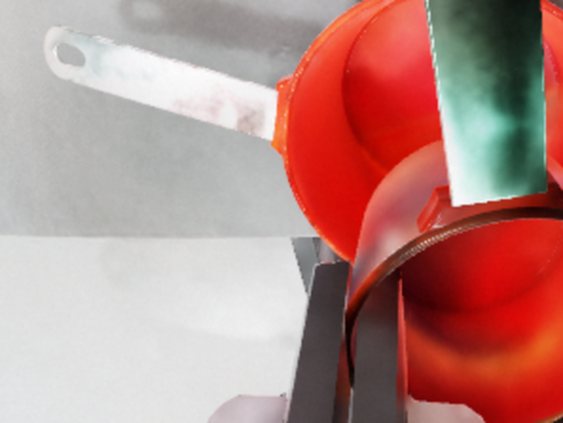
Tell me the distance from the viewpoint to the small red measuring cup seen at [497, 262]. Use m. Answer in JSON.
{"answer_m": 0.125}
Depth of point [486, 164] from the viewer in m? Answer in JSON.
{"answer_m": 0.076}
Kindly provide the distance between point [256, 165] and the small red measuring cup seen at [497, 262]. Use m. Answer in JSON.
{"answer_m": 0.109}
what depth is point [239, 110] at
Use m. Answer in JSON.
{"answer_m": 0.145}
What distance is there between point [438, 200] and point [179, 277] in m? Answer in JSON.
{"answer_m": 1.472}
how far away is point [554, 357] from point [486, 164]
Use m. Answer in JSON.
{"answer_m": 0.061}
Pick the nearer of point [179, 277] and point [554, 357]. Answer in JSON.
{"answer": "point [554, 357]"}
